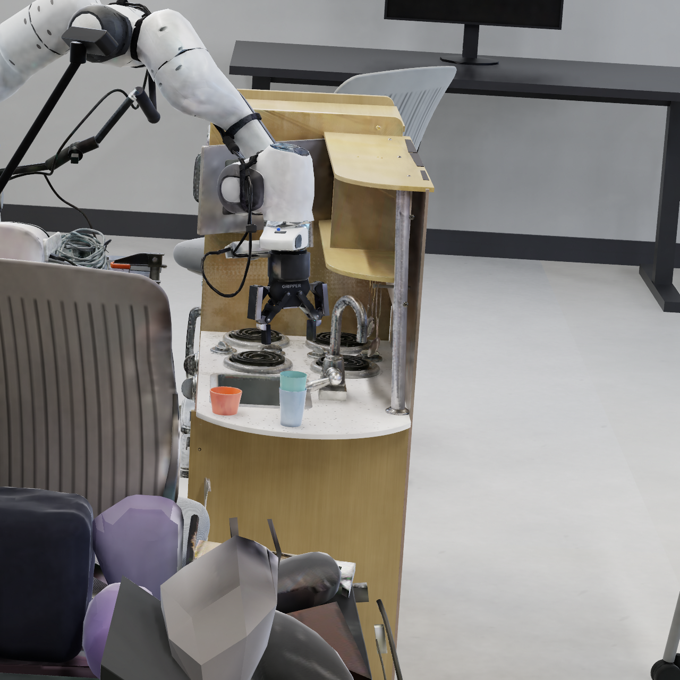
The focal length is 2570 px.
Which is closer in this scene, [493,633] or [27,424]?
[27,424]

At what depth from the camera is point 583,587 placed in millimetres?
5553

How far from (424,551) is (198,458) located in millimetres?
1202

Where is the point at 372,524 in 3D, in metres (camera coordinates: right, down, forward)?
(0.059, 0.336, 4.687)

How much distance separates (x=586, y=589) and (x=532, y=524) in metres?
0.47

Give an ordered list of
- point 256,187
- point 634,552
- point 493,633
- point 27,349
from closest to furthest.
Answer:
point 27,349 < point 256,187 < point 493,633 < point 634,552

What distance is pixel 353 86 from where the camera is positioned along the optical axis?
232.03 inches

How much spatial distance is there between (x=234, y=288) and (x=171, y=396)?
1276 mm

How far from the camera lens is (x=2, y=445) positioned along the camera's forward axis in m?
4.00

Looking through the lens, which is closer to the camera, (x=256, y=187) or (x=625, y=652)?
(x=256, y=187)

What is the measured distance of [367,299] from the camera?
5223 millimetres

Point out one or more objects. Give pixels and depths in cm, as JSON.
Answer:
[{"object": "orange cup", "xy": [221, 404], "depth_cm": 456.3}, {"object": "coiled grey cable", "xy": [71, 241], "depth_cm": 498.9}, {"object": "faucet", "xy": [338, 323], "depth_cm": 473.3}, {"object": "blue cup", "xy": [291, 407], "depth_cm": 450.9}]

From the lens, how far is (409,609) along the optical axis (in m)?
5.34

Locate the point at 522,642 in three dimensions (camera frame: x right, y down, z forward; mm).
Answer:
(367, 608, 5181)

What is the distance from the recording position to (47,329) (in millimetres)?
3882

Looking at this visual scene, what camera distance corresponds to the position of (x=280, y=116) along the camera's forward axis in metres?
5.13

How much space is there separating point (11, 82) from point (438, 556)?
157.0 cm

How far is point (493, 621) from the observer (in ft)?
17.36
